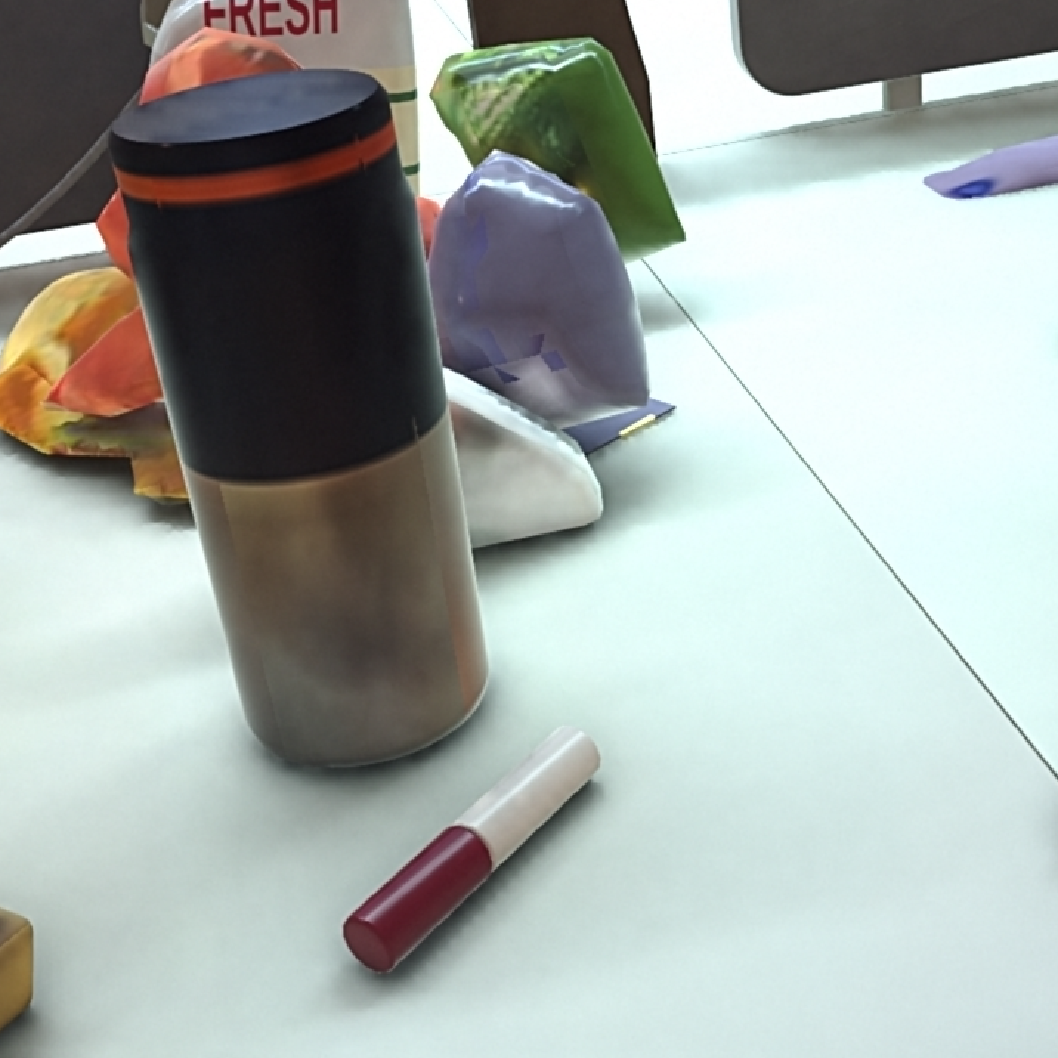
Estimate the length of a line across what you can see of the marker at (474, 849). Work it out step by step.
Actual span ≈ 1.5 cm
Edges: (452, 825), (494, 870)
Apparent span = √((494 − 452)² + (870 − 825)²) = 62 px
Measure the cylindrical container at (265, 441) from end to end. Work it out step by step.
Actual span ≈ 18.3 cm
Edges: (235, 78), (404, 755)
Apparent span = √((404 − 235)² + (755 − 78)²) = 698 px
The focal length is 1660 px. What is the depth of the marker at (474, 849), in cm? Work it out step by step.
Depth = focal length × actual span / apparent span = 1660 × 1.5 / 62 = 40.2 cm
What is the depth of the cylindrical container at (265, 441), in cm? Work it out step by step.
Depth = focal length × actual span / apparent span = 1660 × 18.3 / 698 = 43.5 cm
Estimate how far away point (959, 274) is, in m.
0.737
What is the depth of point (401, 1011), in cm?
37.6
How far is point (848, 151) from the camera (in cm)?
91.8
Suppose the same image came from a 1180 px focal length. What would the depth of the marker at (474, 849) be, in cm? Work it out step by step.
Depth = focal length × actual span / apparent span = 1180 × 1.5 / 62 = 28.5 cm
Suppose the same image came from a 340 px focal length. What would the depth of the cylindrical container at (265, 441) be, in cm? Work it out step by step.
Depth = focal length × actual span / apparent span = 340 × 18.3 / 698 = 8.9 cm
